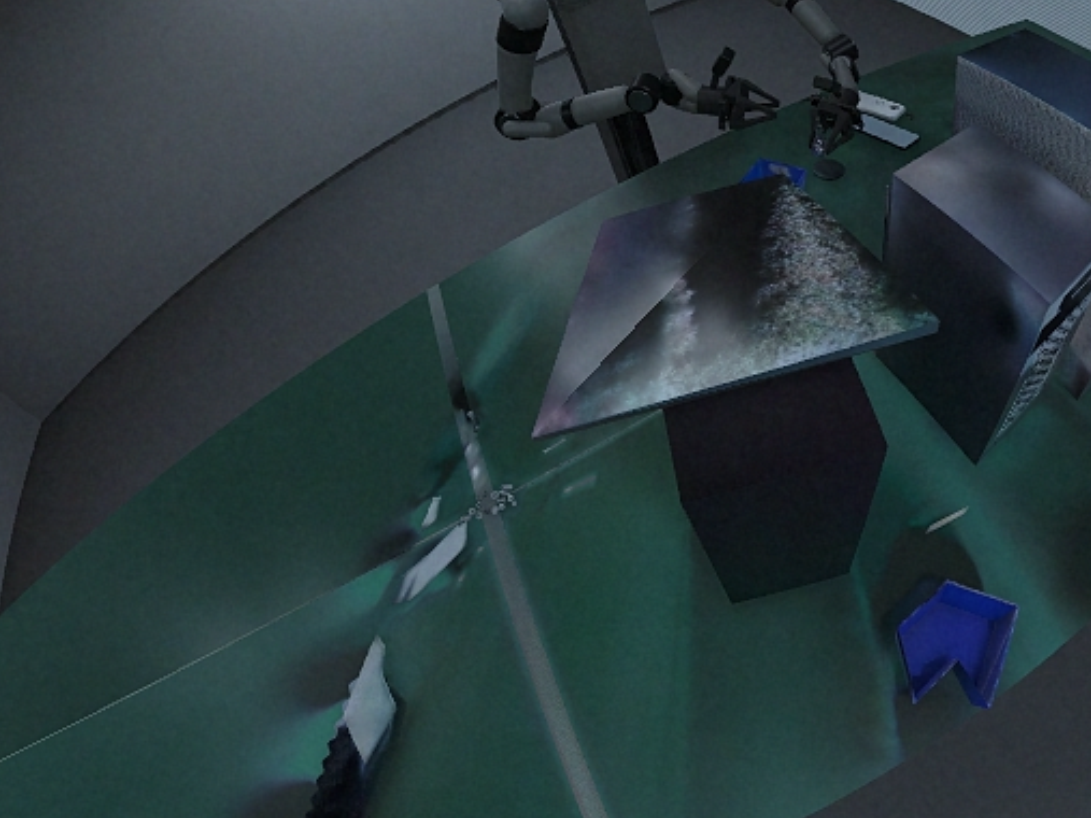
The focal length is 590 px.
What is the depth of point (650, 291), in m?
0.57
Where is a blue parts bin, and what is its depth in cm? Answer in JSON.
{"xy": [928, 649], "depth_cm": 62.7}
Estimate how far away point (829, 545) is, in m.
0.60
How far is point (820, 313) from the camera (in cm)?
49.4
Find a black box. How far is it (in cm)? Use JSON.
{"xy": [769, 524], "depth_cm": 51.9}
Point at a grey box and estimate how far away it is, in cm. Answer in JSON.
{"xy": [1042, 240], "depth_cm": 49.0}
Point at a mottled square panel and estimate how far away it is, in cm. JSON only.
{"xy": [726, 248], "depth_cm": 57.3}
